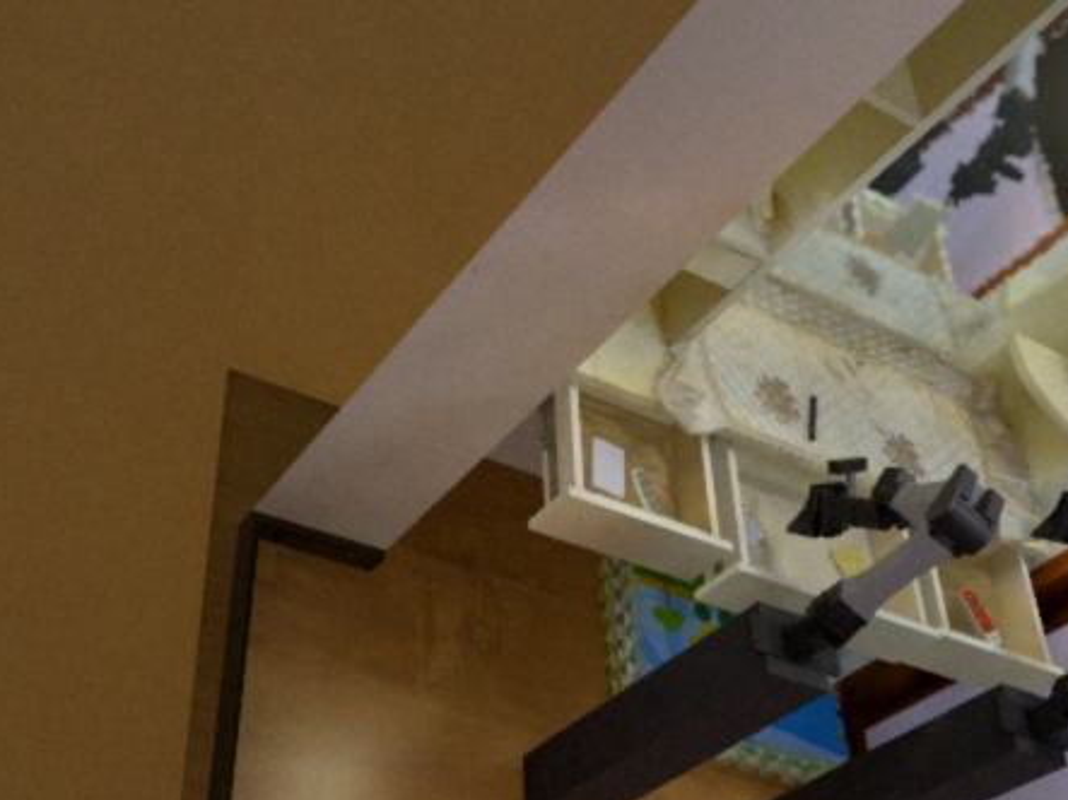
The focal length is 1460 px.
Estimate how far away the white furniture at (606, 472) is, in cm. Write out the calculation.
True size ≈ 34.0 cm
Edge pixels: (542, 451), (715, 508)
Size in pixels = √((715 − 542)² + (508 − 451)²) = 182 px
Distance from the camera = focal length × true size ÷ size in pixels = 1460 × 34.0 ÷ 182 = 272.7 cm
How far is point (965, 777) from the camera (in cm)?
284.4
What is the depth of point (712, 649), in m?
2.63
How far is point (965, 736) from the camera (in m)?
2.86
